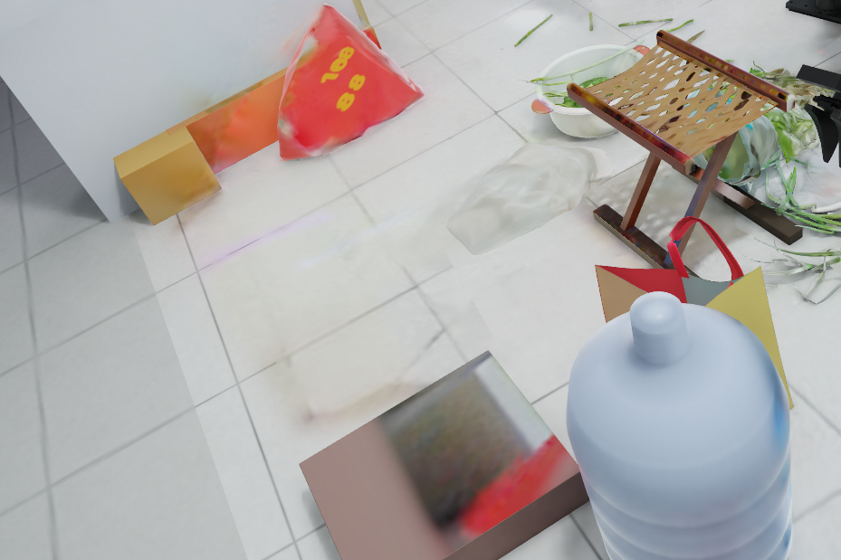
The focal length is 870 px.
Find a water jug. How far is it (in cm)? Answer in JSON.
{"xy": [680, 456], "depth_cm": 92.4}
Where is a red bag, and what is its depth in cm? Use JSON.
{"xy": [320, 112], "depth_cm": 212.2}
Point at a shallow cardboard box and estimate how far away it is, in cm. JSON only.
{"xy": [477, 456], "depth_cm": 134.4}
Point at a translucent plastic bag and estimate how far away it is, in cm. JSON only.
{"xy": [523, 210], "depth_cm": 178.2}
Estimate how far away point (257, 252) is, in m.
2.01
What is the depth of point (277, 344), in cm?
177.4
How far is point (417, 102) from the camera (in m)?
2.26
